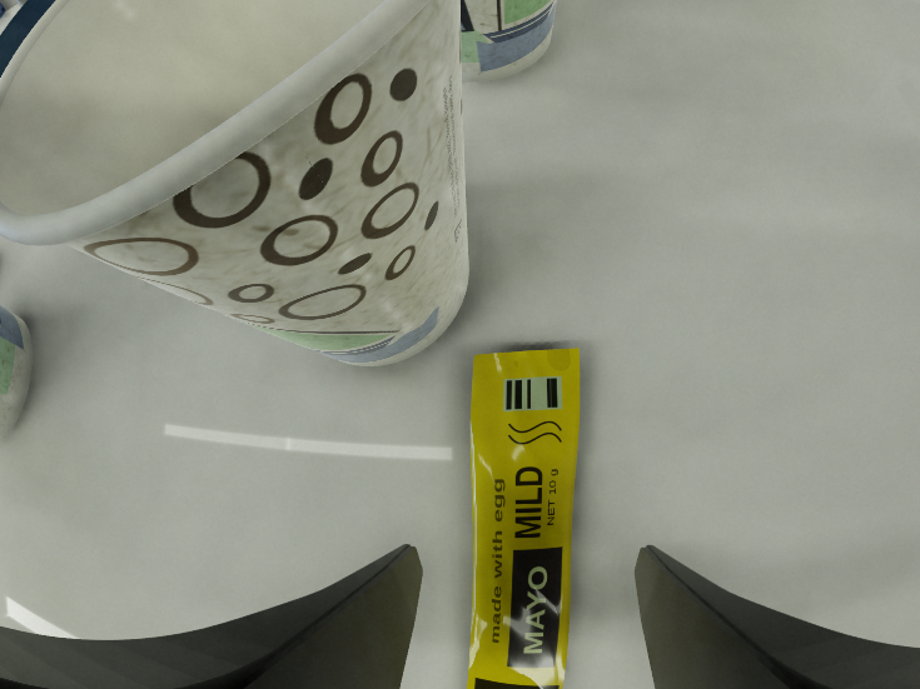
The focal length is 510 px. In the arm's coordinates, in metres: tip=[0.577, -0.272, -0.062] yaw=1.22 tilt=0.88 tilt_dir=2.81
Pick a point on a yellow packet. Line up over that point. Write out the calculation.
Yellow packet: at (540, 442)
Where the gripper would land: (529, 551)
Offset right in the image: about 0.002 m
Offset up in the image: about 0.029 m
Image right, in the arm's axes = (cos(yaw), sin(yaw)) = (cos(1.22), sin(1.22)) = (0.344, 0.939)
Image up, in the arm's axes = (-sin(yaw), cos(yaw)) = (-0.939, 0.344)
Move = offset right * image right + offset up * image up = 0.002 * (0.344, 0.939) + 0.029 * (-0.939, 0.344) = (-0.027, 0.012) m
New position = tip + move = (0.577, -0.272) + (-0.027, 0.012) = (0.550, -0.260) m
Length of the move = sqrt((-0.027)^2 + 0.012^2) = 0.030 m
Lined up to begin with (within 0.02 m)? 0.030 >= 0.02, so no
